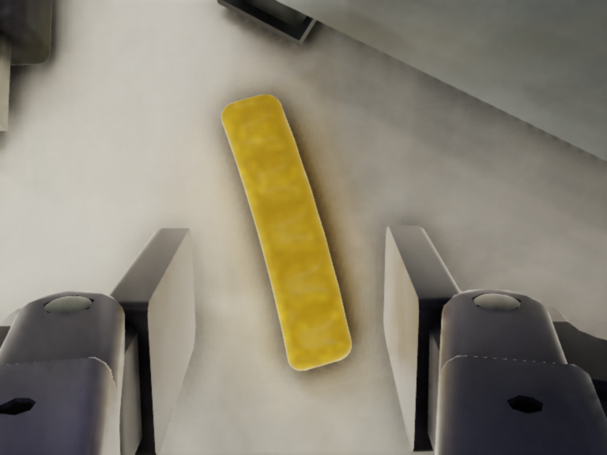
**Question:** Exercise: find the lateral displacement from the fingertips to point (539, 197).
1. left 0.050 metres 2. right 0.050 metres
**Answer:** 2

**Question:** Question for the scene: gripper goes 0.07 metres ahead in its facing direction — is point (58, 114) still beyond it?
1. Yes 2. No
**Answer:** 2

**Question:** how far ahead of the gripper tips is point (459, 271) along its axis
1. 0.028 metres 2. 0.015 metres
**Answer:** 2

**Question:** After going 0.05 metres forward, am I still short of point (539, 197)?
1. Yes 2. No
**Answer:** 2

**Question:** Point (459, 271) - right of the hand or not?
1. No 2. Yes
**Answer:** 2

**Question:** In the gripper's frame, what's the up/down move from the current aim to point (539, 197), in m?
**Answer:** up 0.011 metres

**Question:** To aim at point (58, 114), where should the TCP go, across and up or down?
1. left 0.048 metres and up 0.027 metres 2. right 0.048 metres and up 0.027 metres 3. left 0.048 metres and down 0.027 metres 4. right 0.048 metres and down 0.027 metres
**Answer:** 1

